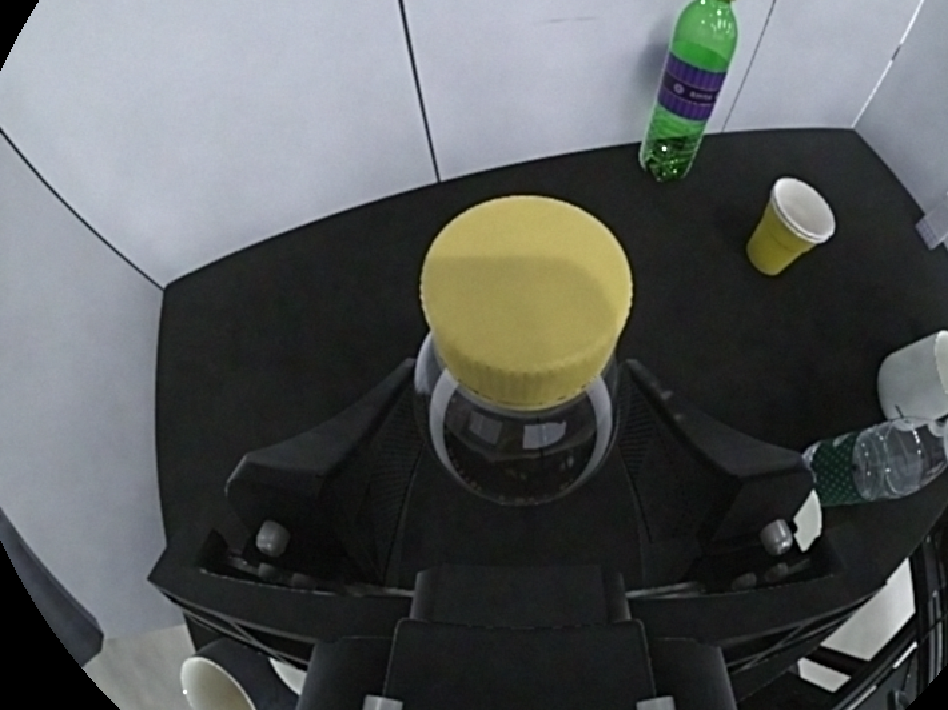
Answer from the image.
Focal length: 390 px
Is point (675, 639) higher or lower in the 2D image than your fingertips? lower
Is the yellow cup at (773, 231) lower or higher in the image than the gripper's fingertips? higher
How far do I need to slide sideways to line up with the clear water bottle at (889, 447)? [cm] 24.9 cm right
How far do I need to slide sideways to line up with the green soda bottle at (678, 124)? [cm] 15.9 cm right
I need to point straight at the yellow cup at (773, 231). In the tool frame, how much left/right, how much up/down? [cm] 24.5 cm right, 1.5 cm up
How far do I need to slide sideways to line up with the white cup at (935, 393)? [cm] 40.6 cm right
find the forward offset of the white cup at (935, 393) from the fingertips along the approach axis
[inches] 2.3 in
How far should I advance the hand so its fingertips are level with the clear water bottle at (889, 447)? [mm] 9 mm
